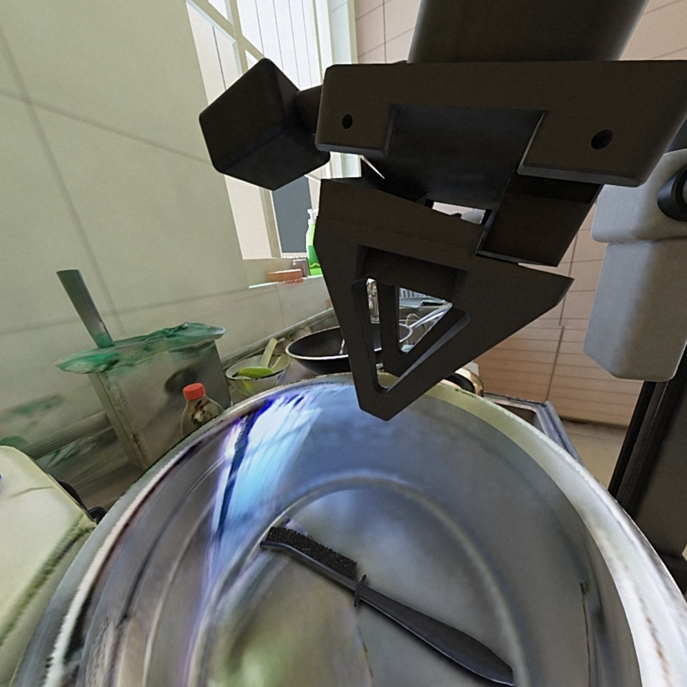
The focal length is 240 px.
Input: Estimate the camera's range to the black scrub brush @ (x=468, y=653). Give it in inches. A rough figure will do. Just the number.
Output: 7
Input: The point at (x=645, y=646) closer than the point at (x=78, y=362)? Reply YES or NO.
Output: YES
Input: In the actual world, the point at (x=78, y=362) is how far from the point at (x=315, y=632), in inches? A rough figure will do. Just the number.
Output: 15
